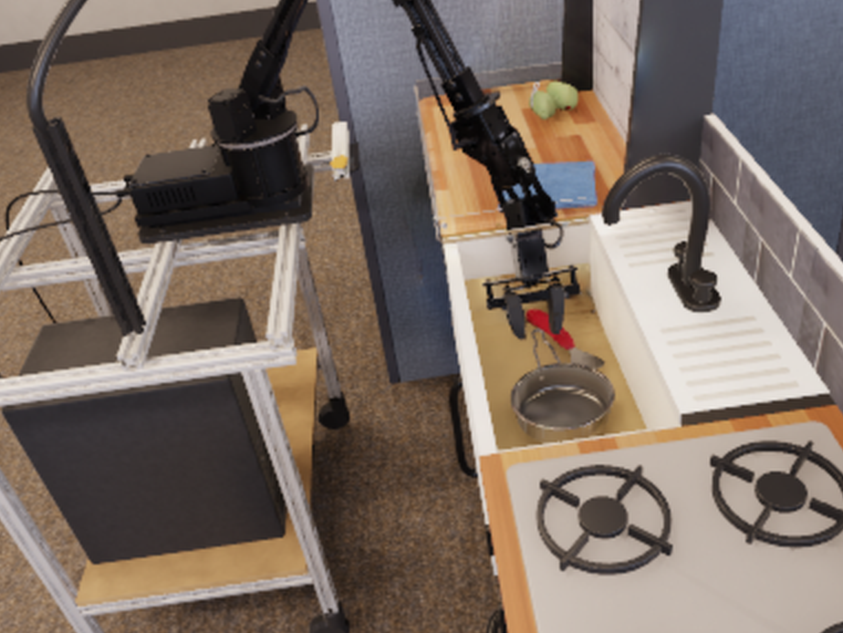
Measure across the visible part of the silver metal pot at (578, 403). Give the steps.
True size ≈ 9.6 cm
Opposite edges: (524, 375), (601, 431)
Apparent size = √((601 − 524)² + (431 − 375)²) = 95 px
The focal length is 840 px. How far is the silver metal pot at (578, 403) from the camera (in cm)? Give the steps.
Depth = focal length × true size ÷ apparent size = 840 × 9.6 ÷ 95 = 84.9 cm
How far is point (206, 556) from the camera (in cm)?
105.3
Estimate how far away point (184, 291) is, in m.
1.864
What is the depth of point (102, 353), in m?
0.956
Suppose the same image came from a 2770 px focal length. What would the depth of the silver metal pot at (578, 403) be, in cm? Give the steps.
Depth = focal length × true size ÷ apparent size = 2770 × 9.6 ÷ 95 = 279.9 cm
